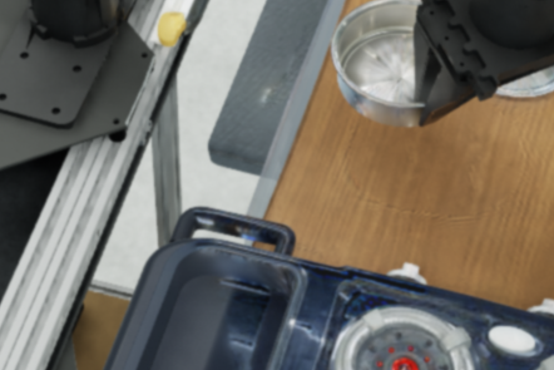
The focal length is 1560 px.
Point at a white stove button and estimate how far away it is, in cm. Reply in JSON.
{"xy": [518, 341], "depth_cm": 97.2}
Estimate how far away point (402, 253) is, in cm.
105.9
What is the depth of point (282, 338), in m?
0.96
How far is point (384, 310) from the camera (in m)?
0.97
